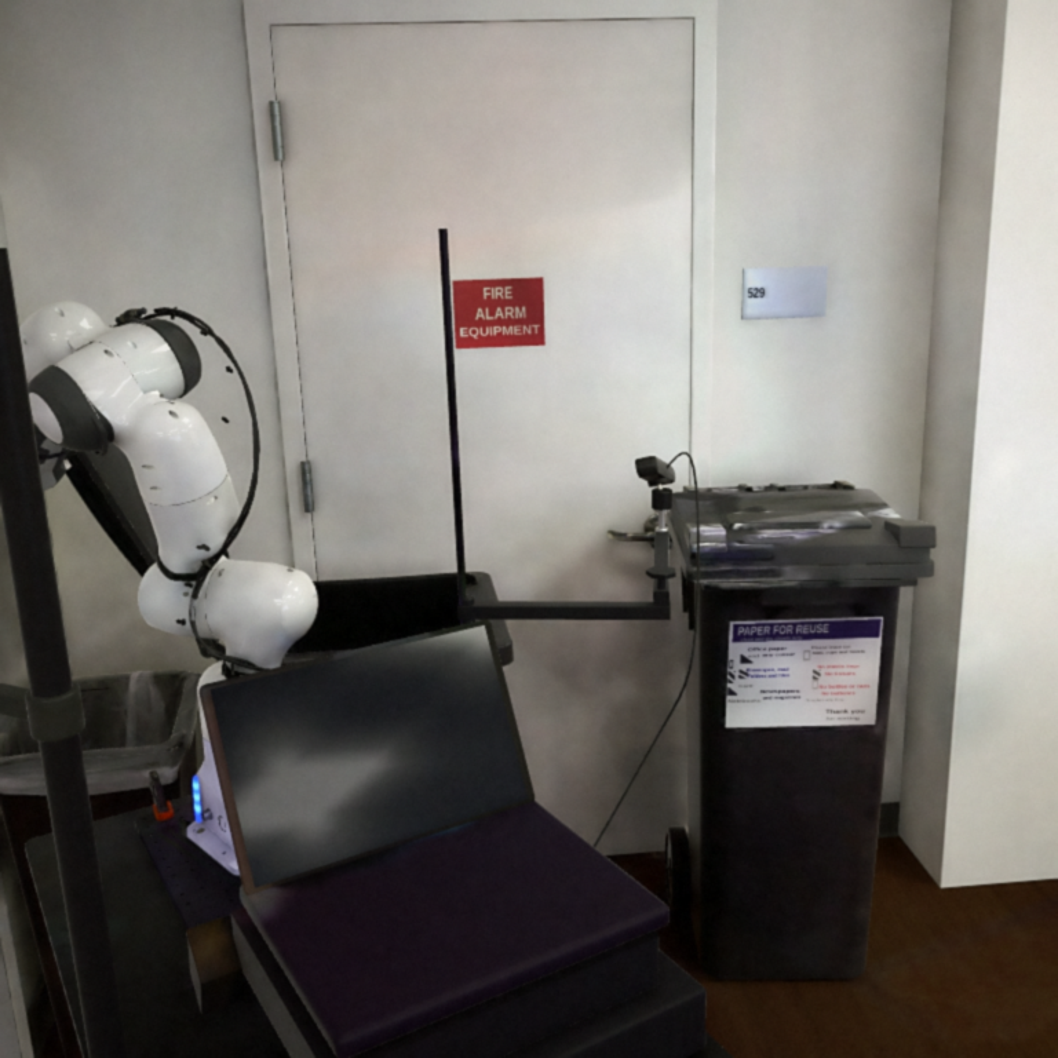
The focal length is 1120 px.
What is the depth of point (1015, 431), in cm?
250.3
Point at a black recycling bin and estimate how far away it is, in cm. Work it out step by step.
Pixel: (818, 758)
Opposite edges: (774, 979), (820, 483)
Size in pixels = sqrt((820 - 774)**2 + (979 - 483)**2) = 498 px
Physical size ~ 110.0 cm
Distance from the camera = focal length * physical size / size in pixels = 1120 * 110.0 / 498 = 247.4 cm
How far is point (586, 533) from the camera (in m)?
2.73
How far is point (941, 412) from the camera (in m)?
2.65
